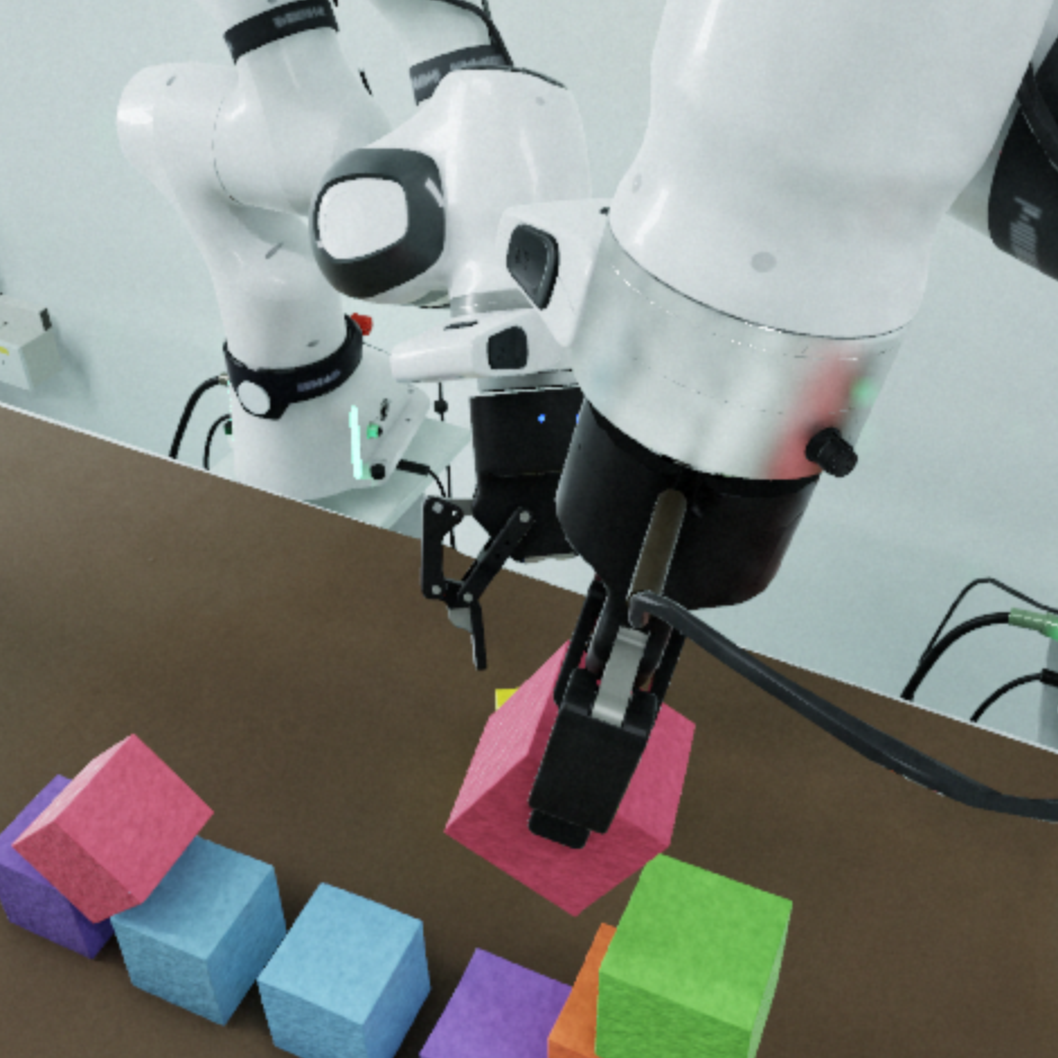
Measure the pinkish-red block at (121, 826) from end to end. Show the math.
Actual span ~ 8.4 cm
Opposite edges: (60, 891), (173, 772)
Span in pixels = sqrt((173 - 60)**2 + (891 - 772)**2) = 164 px
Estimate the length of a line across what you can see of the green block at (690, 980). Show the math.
Actual span ~ 7.1 cm
Opposite edges: (607, 951), (769, 1008)
Span in pixels = sqrt((769 - 607)**2 + (1008 - 951)**2) = 172 px
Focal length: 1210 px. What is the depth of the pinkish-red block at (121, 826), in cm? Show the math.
Distance = focal length * actual span / span in pixels = 1210 * 8.4 / 164 = 62.0 cm
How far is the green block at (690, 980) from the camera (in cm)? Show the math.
Distance = focal length * actual span / span in pixels = 1210 * 7.1 / 172 = 49.9 cm
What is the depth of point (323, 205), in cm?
72.3
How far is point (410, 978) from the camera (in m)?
0.634
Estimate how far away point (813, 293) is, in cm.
29.4
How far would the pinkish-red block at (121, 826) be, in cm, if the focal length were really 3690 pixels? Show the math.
Distance = focal length * actual span / span in pixels = 3690 * 8.4 / 164 = 189.0 cm
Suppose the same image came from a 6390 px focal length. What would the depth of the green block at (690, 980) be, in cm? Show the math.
Distance = focal length * actual span / span in pixels = 6390 * 7.1 / 172 = 263.8 cm
